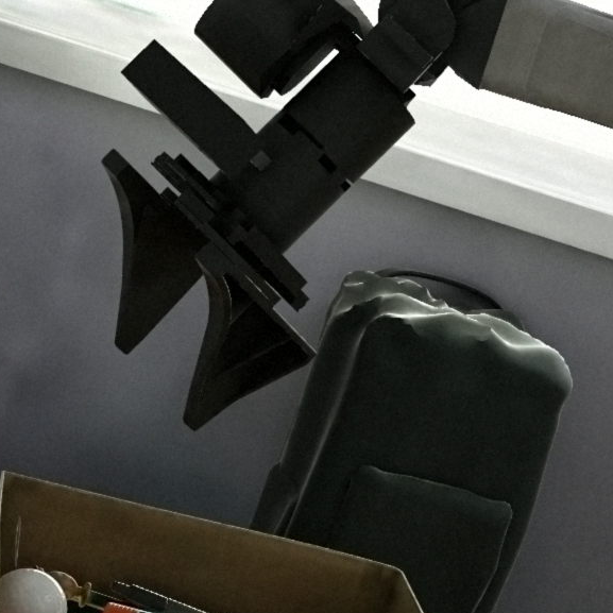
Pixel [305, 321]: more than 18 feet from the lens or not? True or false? False.
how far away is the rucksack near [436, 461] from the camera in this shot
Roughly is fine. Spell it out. Nine feet.
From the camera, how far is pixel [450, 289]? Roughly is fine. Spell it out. Nine feet.
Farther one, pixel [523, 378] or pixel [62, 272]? Pixel [62, 272].
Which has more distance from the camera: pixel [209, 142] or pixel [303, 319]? Pixel [303, 319].
